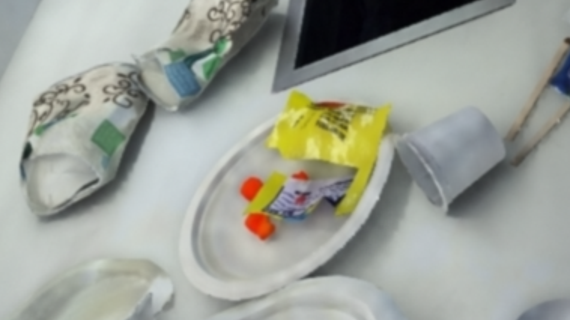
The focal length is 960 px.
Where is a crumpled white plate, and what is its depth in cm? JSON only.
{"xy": [127, 310], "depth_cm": 59.8}
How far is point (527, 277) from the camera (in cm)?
46.3
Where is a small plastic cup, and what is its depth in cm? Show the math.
Location: (448, 172)
Edges: (431, 123), (475, 181)
Size in the image = sqrt((475 - 431)^2 + (181 - 123)^2) = 73 px
True size ≈ 3.9 cm
Depth = focal length * true size / size in the image = 960 * 3.9 / 73 = 51.3 cm
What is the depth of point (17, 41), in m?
0.991
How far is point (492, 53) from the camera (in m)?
0.594
